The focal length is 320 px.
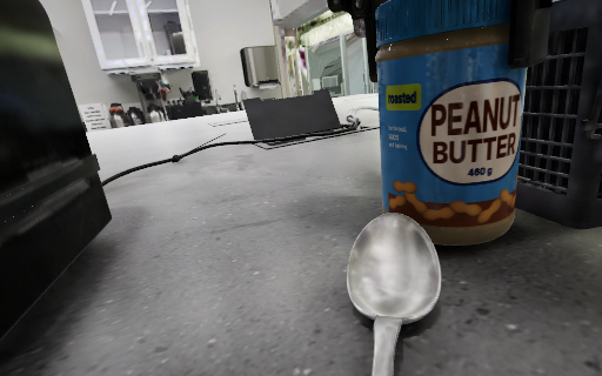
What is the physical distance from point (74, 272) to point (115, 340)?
8.9 cm

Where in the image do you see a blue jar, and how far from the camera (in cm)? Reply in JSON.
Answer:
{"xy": [469, 178], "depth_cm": 15.6}

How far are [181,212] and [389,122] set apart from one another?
198mm

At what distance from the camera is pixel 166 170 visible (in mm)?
459

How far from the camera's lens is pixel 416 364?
0.109 metres

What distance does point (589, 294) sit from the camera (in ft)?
0.432

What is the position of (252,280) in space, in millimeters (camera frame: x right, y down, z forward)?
(-26, 49, 169)

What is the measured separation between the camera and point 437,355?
112 mm

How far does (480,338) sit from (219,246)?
15.3 centimetres

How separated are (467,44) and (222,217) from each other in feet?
0.657

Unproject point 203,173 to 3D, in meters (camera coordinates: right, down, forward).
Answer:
(-0.126, -0.019, 0.418)

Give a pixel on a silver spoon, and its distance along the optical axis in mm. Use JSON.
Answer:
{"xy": [410, 261], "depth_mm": 144}

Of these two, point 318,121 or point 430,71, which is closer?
point 430,71

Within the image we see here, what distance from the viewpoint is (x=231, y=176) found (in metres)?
0.384

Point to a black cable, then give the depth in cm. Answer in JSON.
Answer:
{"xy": [201, 148], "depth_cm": 54.7}

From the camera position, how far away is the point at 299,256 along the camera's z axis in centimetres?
18.7

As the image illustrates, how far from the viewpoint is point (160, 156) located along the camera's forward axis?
583mm

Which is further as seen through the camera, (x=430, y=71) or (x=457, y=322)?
(x=430, y=71)

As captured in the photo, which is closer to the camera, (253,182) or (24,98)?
(24,98)

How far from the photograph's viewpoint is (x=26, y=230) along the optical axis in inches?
5.72
